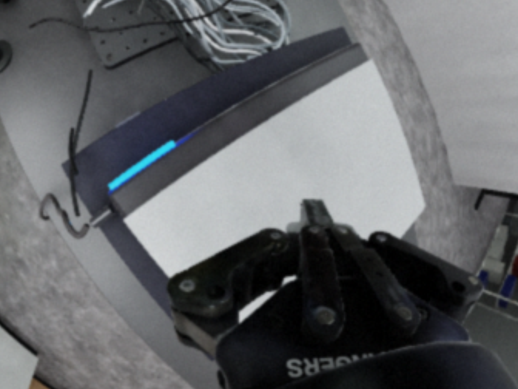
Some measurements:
nearest to gripper (the surface at column 14, row 31 | the surface at column 239, row 19):
The surface at column 239, row 19
left/right shift for the surface at column 282, row 115:
Left 0.4 inches
Camera frame vertical offset sign from the tool axis for the surface at column 282, row 115:
Up
jaw tips to the surface at column 282, row 115 forward along the gripper's pointing direction:
4.7 inches
